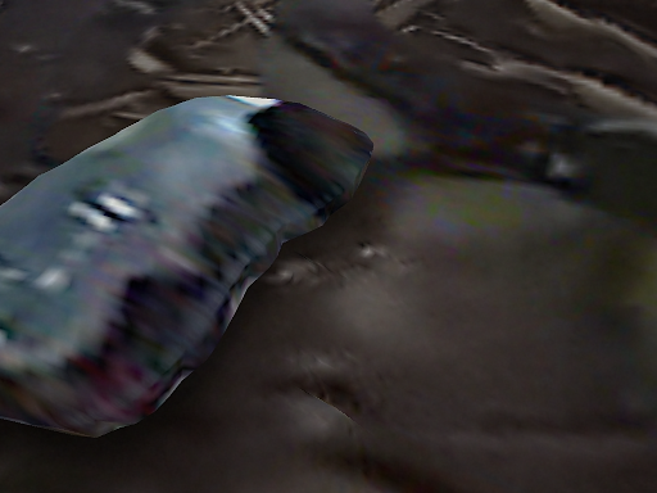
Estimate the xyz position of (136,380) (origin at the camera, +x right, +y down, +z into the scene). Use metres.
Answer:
(-0.053, 0.037, 0.209)

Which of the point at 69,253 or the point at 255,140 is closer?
the point at 69,253

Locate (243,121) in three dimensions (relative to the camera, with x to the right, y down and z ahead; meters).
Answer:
(-0.031, -0.046, 0.278)

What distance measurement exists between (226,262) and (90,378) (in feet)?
0.189

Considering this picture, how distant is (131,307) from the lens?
0.219 meters

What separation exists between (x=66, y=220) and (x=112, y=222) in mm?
14

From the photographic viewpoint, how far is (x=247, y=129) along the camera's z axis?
0.274 meters

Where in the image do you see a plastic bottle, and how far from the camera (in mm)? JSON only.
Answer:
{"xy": [145, 230], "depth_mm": 236}

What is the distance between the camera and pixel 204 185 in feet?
0.831

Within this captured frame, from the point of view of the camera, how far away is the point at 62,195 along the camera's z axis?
0.242 m

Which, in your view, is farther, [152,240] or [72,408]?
[152,240]

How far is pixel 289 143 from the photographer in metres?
0.273

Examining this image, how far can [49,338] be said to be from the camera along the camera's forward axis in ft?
0.676

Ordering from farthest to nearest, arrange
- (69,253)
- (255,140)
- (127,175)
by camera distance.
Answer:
(255,140) → (127,175) → (69,253)

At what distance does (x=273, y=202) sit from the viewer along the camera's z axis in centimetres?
25.9

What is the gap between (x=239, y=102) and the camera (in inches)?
11.48
